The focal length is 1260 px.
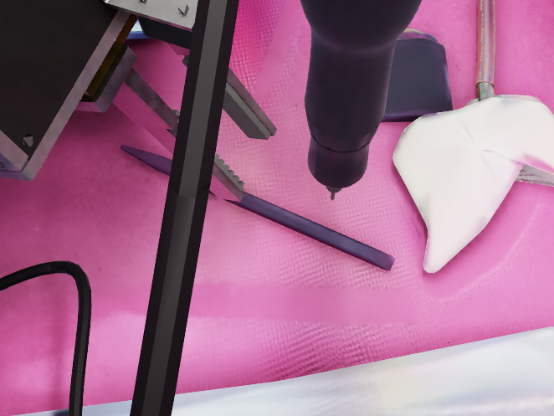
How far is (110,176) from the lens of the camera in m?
0.587

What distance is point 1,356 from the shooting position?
0.552m

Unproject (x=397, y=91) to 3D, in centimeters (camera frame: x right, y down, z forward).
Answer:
(5.7, -5.5, 60.1)

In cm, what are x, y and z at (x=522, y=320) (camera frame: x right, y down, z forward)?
(10.7, 4.9, 56.3)

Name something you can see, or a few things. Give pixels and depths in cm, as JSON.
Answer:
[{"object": "white crumpled cloth", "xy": [521, 144], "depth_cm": 58.3}, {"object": "dark thin rod", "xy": [283, 213], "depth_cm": 57.6}]

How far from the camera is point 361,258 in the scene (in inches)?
22.41

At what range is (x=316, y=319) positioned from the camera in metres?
0.562

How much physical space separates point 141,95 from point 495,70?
0.205 metres

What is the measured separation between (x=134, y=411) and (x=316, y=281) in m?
0.423

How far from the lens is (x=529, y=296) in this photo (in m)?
0.568

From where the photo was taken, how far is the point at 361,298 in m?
0.566

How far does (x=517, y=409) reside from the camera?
51.8 cm

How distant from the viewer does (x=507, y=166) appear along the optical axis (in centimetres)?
58.0
